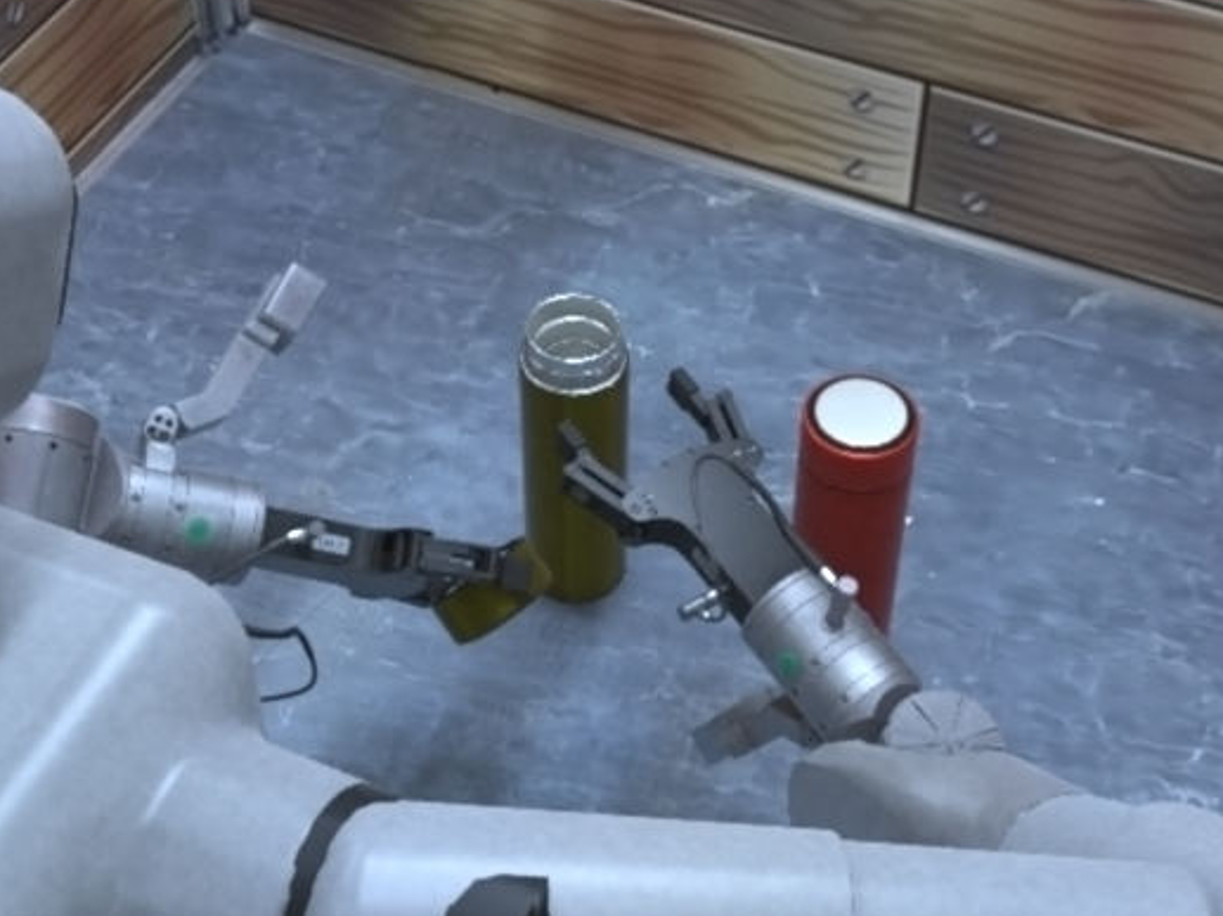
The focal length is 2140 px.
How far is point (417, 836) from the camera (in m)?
0.690
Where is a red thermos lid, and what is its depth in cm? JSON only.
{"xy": [857, 427], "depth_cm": 117.6}
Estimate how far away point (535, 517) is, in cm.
132.3
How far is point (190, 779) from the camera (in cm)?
70.8
